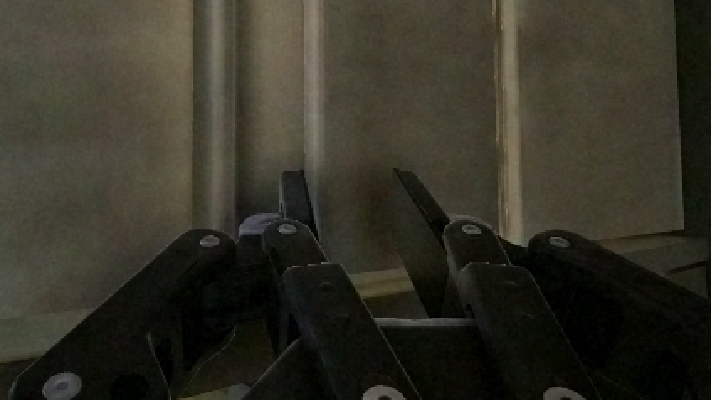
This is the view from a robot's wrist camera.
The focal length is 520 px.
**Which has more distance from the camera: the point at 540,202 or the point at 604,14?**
The farther one is the point at 604,14.

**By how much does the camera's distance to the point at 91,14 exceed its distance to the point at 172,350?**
Just about 21 millimeters.

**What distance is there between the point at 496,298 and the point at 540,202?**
roughly 213 millimeters

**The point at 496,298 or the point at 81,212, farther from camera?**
It would be the point at 81,212.

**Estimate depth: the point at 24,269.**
The camera is 111 millimeters from the point at 24,269.

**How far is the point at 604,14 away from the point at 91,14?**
I get 343 millimeters.

